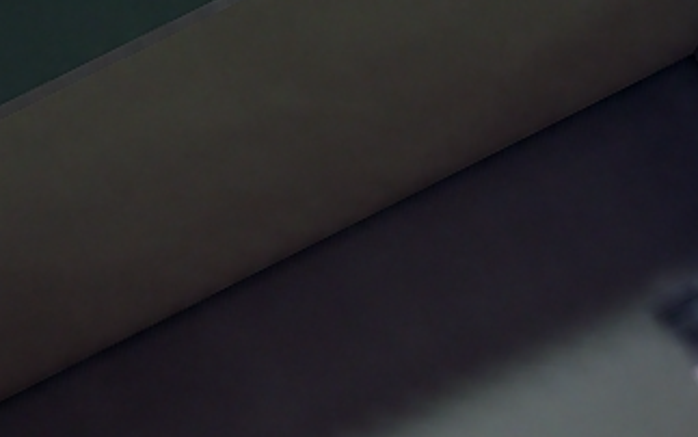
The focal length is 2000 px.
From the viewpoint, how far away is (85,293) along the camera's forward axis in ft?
3.402

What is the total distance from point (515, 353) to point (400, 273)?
0.082 meters

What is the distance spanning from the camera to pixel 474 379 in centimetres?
117.1

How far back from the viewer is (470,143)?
1155 millimetres

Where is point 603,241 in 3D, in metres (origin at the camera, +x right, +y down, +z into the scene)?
(0.151, 0.014, 1.194)

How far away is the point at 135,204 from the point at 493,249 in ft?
1.036

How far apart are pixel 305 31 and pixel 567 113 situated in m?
0.400

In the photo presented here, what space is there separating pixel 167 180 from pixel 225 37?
5.89 inches

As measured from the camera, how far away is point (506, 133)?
1175 mm

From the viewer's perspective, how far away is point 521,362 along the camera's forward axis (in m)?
1.174

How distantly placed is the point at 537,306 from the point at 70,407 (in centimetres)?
28.1

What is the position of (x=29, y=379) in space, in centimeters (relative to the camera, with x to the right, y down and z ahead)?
(-18.6, 9.3, 114.8)

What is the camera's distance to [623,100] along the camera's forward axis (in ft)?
3.991

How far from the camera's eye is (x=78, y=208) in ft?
2.955

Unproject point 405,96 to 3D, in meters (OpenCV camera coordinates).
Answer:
(0.028, -0.061, 0.998)

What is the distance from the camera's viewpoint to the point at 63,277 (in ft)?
3.251

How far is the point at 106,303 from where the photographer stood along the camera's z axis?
1.079 metres
